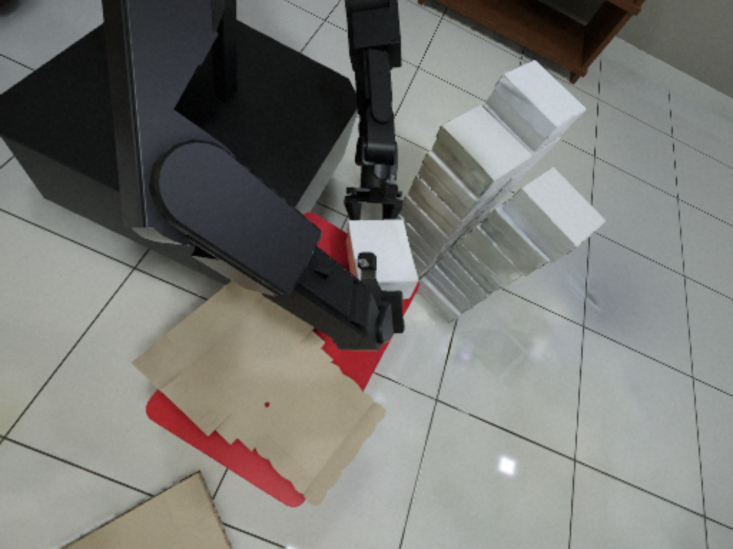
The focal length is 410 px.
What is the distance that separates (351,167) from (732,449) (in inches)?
56.18

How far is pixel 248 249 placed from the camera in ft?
1.240

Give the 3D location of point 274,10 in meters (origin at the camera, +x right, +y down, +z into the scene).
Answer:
(-0.344, -0.983, 1.513)

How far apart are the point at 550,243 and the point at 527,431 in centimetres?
56.8

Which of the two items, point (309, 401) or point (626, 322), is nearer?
point (309, 401)

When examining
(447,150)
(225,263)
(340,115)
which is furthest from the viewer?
(340,115)

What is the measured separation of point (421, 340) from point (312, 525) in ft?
1.622

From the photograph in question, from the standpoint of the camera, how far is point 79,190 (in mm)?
841

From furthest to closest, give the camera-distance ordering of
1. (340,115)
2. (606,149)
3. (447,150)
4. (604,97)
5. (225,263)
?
(604,97)
(606,149)
(340,115)
(447,150)
(225,263)

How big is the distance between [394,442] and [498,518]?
0.297 metres

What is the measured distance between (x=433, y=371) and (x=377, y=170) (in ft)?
1.803

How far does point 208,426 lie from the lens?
25.91 inches

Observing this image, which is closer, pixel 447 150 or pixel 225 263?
pixel 225 263

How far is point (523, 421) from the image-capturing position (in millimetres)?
1067

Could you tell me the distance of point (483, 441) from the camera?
39.91 inches

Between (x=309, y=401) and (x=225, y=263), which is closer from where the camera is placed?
(x=225, y=263)

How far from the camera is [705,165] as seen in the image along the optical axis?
6.127 feet

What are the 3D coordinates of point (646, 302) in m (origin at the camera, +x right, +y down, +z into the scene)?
(0.951, 0.095, 1.380)

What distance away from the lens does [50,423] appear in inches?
31.19

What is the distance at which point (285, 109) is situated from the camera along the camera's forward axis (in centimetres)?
98.6

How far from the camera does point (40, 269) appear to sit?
2.979 feet

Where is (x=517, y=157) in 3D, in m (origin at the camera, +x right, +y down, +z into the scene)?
(0.281, -0.217, 0.756)

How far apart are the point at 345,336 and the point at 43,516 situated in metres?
0.686
